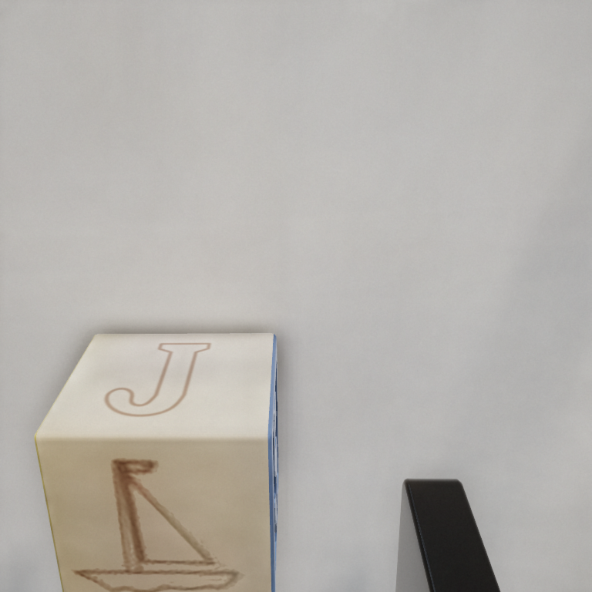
Operator: Which is at a greater distance from the camera, pixel (x=395, y=402) or the letter block located at (x=136, y=463)? Tell me briefly.
Robot: Farther: pixel (x=395, y=402)
Operator: How far apart, point to point, are pixel (x=521, y=278) and the letter block located at (x=136, y=463)? Tell me briefly.
Robot: roughly 66 mm
Operator: Is pixel (x=427, y=455) at less than 52 mm from the camera? (yes/no)
Robot: No
Operator: What depth would a depth sensor at the camera report for pixel (x=521, y=278)? Answer in a sentence.
Robot: I'd estimate 110 mm.
Operator: Give the depth of pixel (x=146, y=294) relative to the camera. Answer in a sentence.
Robot: I'd say 111 mm.
Operator: depth from camera for pixel (x=251, y=348)
Tell me briefly.
Robot: 107 mm from the camera.
